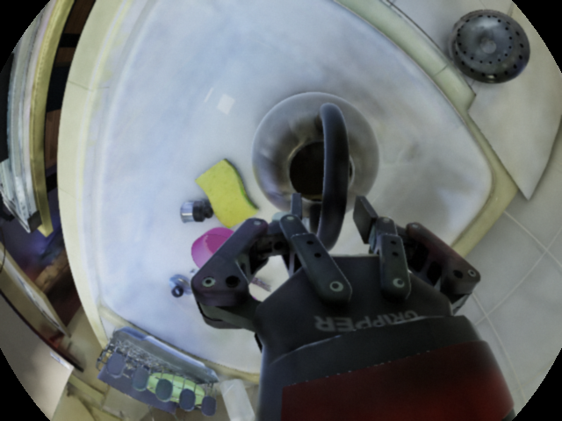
When the metal strainer and the grey dish rack at (147, 349) are compared by camera distance, the farther is the grey dish rack.
The real width of the small cylinder is roughly 4 cm.
